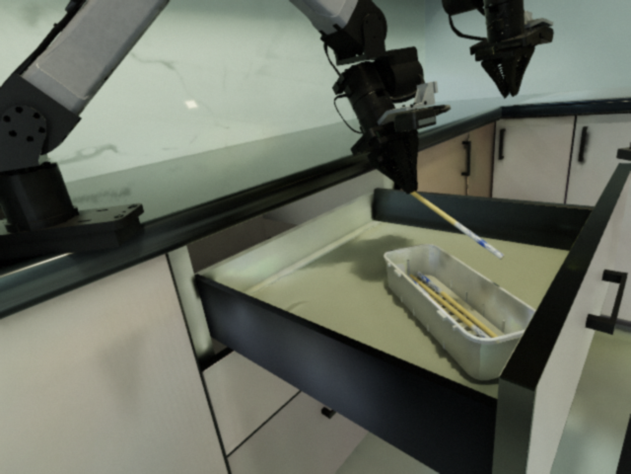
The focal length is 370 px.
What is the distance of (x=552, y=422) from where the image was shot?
32.0 cm

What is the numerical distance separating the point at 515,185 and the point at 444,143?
51.6 centimetres

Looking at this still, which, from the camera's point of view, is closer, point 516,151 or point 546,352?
point 546,352

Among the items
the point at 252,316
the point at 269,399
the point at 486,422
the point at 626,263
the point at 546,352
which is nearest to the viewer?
the point at 546,352

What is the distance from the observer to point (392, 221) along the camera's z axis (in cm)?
92.5

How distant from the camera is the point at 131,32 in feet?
1.30

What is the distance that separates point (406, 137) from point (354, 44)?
15.0 centimetres

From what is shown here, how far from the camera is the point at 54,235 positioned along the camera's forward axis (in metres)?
0.39

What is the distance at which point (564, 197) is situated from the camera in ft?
4.42

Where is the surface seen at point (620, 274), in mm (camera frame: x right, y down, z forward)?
(400, 48, 490)

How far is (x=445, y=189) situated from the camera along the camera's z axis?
3.837ft

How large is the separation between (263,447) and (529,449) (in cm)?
60.8

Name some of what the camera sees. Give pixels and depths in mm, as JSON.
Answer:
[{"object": "chopstick", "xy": [467, 232], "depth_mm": 491}]

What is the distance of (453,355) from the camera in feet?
1.46

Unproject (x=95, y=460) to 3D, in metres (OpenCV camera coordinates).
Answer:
(-0.288, 0.292, 0.488)

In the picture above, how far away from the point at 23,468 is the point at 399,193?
2.630 ft

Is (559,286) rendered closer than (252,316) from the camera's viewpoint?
Yes

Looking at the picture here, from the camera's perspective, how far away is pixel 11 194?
0.38m
